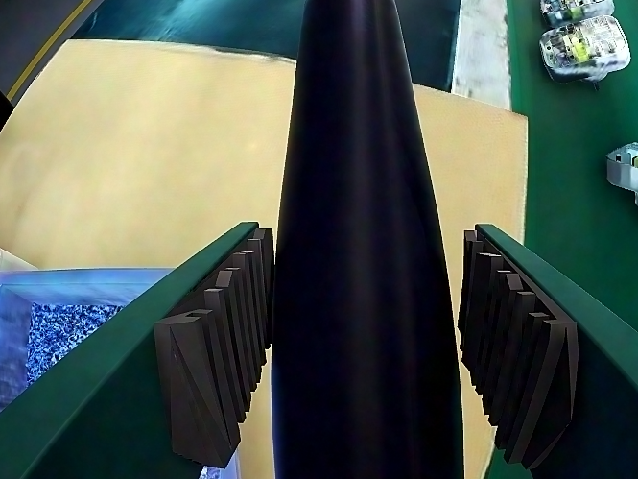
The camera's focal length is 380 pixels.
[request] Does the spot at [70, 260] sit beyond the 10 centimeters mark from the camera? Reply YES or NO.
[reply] YES.
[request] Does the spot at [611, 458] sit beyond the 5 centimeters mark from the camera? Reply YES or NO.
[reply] NO.
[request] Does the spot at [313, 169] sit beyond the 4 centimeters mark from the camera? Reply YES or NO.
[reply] YES.
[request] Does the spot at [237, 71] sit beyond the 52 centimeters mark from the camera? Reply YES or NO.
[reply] NO.
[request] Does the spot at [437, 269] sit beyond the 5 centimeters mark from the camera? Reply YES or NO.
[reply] YES.
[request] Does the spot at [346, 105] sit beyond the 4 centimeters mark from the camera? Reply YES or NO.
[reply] YES.
